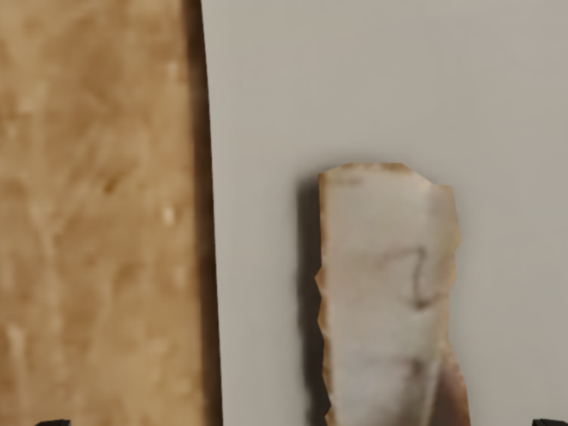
Operator: How far is the jagged grey fragment at (374,403) located from the spot at (474,219)? Report lengths in cm. Just the number.
Robot: 5.2
Operator: the camera and the jagged grey fragment at (374,403) less than 10 centimeters apart? Reply YES or NO.
Robot: NO
Operator: is the camera less than 9 centimeters away from the spot at (418,358)
Reply YES or NO.
Robot: NO
Operator: From this vantage point, how far off is the spot at (282,141)? Report lengths in cm. Just the number.
Robot: 16.2
Operator: How far from the camera would you say the spot at (108,99) is? Report lengths in cm. Just the number.
Robot: 16.1
Operator: Work out how far the spot at (368,9) is from the camera's viewpoint. Report lengths in cm. Just the number.
Robot: 16.2
Operator: Give me the range from the camera to the spot at (39,281). Report lengths in cm. Just the number.
Robot: 16.1
